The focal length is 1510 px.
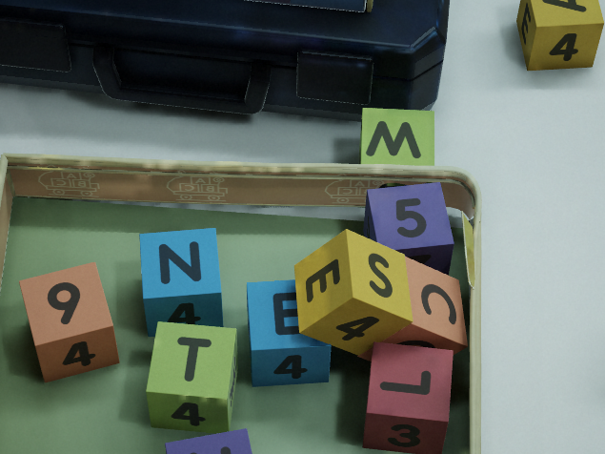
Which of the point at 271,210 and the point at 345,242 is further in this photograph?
the point at 271,210

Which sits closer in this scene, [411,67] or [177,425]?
[177,425]

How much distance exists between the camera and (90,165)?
1.005m

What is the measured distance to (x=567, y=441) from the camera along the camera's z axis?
948 mm

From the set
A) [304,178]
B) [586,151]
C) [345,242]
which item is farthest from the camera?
[586,151]

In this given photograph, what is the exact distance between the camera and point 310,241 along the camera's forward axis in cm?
102.6

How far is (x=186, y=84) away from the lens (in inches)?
42.04

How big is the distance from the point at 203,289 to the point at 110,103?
0.684 feet

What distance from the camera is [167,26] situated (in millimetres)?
1021

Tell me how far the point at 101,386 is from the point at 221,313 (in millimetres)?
89

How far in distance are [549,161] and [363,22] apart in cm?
16.9

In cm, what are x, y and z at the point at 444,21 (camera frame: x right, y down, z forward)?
(9.7, -14.1, 103.5)

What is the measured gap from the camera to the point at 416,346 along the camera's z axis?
0.927m

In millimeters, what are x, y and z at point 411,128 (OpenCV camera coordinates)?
(74, -67, 1022)

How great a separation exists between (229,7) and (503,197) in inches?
9.10

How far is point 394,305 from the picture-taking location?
908mm

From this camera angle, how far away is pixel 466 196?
1020 millimetres

